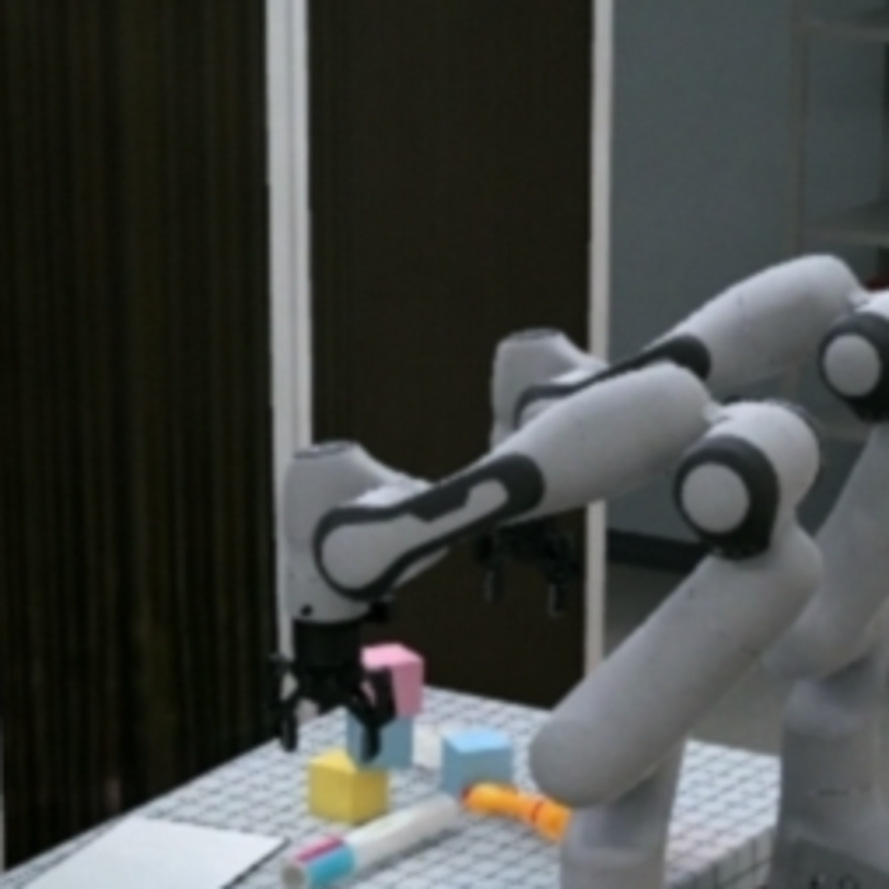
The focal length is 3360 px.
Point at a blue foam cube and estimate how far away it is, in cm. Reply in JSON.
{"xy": [460, 750], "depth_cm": 424.8}
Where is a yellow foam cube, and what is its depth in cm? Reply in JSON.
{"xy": [327, 796], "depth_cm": 420.3}
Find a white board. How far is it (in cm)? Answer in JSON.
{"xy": [127, 866], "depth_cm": 403.8}
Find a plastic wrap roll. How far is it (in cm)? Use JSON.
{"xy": [337, 855], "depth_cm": 398.4}
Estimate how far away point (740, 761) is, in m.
4.433
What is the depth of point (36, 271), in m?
4.553
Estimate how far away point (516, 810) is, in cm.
419.0
